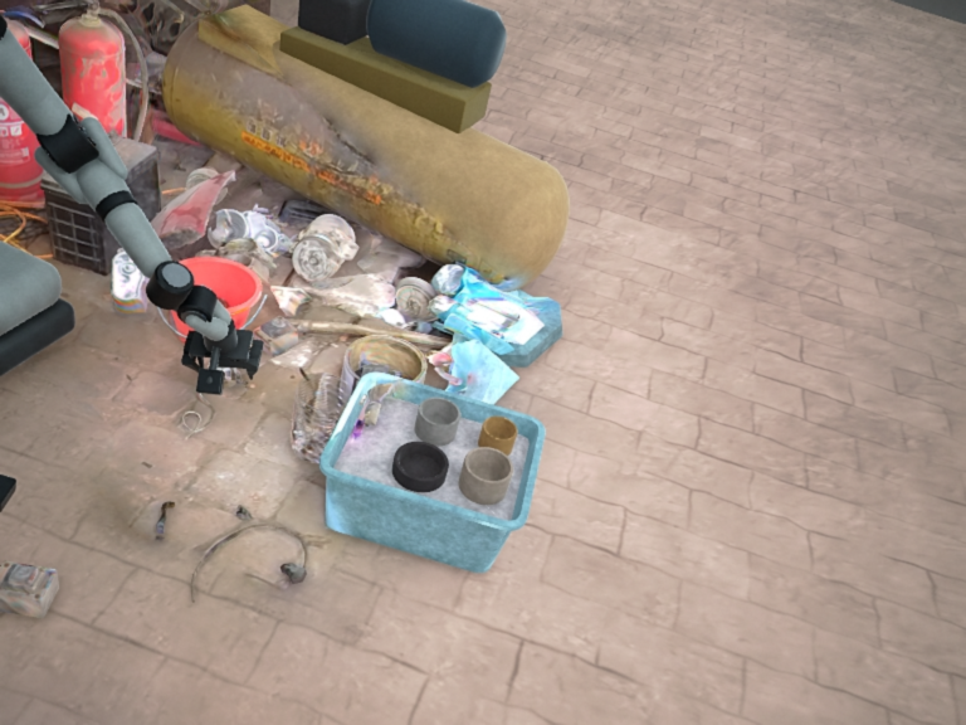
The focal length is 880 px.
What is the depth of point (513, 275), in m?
1.84
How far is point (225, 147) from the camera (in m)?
1.98
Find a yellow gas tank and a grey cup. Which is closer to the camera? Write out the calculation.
Yellow gas tank: at (356, 151), depth ≈ 184.0 cm
Grey cup: at (429, 421), depth ≈ 143.3 cm
Compare the depths: 143.3 < 184.0
Closer to the camera: grey cup
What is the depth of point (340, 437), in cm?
140.0
